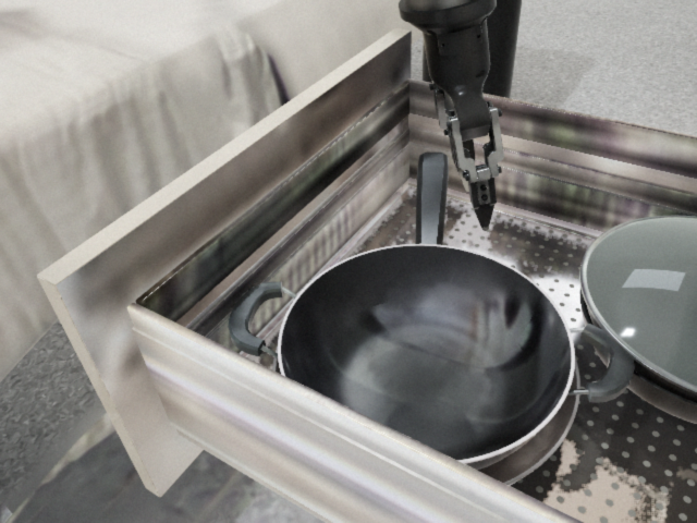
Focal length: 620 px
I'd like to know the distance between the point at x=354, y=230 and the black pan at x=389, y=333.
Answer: They're about 14.5 centimetres apart.
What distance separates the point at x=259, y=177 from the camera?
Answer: 52.5 centimetres or so.
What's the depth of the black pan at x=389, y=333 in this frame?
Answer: It's roughly 56.4 centimetres from the lens.
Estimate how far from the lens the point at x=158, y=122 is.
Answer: 69.3 centimetres from the camera.
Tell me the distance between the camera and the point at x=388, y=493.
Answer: 36.4 centimetres, roughly.
